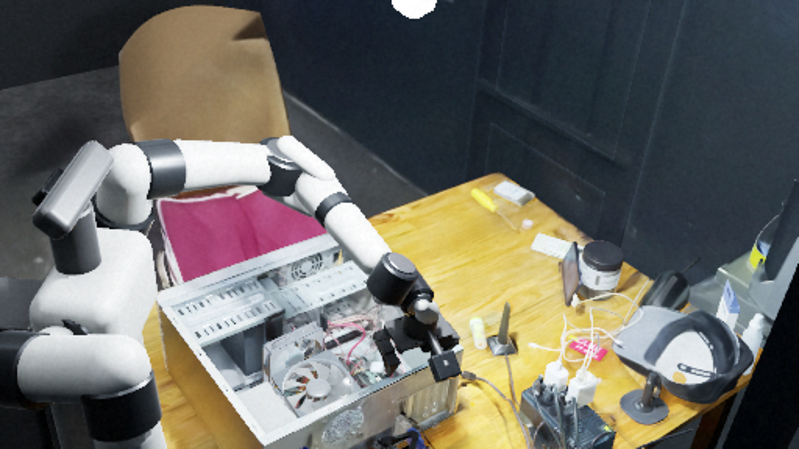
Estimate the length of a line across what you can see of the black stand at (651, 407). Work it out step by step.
Physical span ≈ 8.3 cm
Opposite edges: (636, 389), (661, 420)
Span in the image = √((661 - 636)² + (420 - 389)²) = 40 px
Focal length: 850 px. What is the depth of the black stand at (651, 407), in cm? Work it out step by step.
Depth = focal length × physical span / span in the image = 850 × 8.3 / 40 = 176.4 cm
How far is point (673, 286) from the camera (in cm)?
193.1
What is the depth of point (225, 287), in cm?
166.4
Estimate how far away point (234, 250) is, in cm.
243.3
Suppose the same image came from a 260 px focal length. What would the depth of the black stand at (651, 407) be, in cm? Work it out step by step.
Depth = focal length × physical span / span in the image = 260 × 8.3 / 40 = 54.0 cm
